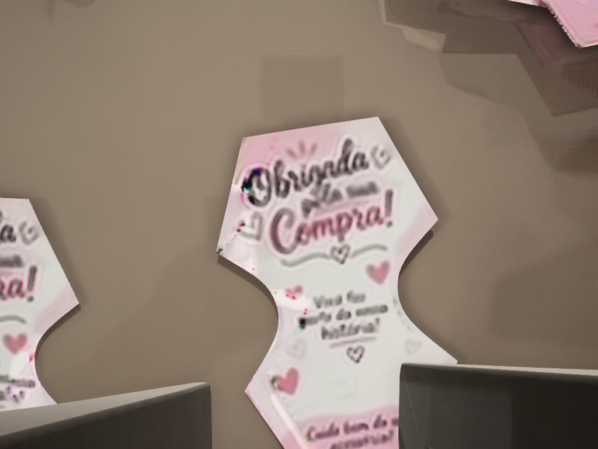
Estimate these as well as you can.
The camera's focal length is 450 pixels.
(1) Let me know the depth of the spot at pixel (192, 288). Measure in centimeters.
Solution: The spot at pixel (192, 288) is at a depth of 10.8 cm.
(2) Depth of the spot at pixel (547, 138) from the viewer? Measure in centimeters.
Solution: Relative to the camera, the spot at pixel (547, 138) sits at a depth of 10.5 cm.
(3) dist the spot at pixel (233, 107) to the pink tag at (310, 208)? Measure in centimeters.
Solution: The spot at pixel (233, 107) and the pink tag at (310, 208) sit about 2.9 cm from each other.
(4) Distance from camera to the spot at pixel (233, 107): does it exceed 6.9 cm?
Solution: Yes
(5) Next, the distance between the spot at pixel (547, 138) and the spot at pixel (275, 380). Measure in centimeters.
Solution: Measured in 3D, the distance from the spot at pixel (547, 138) to the spot at pixel (275, 380) is 8.5 cm.
